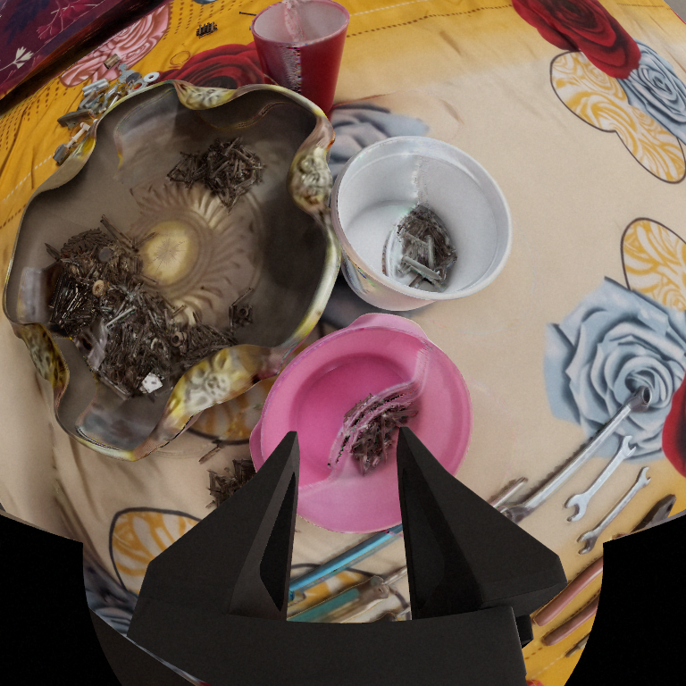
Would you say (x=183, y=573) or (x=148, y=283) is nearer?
(x=183, y=573)

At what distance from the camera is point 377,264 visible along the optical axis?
0.884ft

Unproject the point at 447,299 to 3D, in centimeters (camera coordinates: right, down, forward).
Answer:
(5.9, -2.5, 19.4)

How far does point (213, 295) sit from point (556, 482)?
323 mm

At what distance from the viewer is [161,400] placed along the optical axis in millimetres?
245

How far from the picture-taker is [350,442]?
250 millimetres

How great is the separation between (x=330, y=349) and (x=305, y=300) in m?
0.054

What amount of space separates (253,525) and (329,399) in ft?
0.618

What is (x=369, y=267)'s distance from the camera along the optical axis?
19.2cm

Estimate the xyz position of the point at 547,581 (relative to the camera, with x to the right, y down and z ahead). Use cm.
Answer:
(3.7, 4.3, 4.6)

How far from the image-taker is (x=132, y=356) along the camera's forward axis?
0.243 meters

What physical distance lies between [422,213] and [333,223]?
0.112m

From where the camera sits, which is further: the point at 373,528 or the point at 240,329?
the point at 240,329

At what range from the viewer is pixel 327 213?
19.7 centimetres

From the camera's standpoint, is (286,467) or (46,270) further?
(46,270)

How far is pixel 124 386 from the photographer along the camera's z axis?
0.242m

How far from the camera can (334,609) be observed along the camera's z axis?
219 mm

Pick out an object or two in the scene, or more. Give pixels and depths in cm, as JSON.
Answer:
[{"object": "large long screwdriver", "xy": [369, 594], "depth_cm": 22.2}, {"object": "white plastic cup", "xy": [376, 202], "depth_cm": 27.2}, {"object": "pliers", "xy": [572, 589], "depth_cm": 22.8}, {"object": "large ornate metal bowl", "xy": [146, 131], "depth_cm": 26.5}]
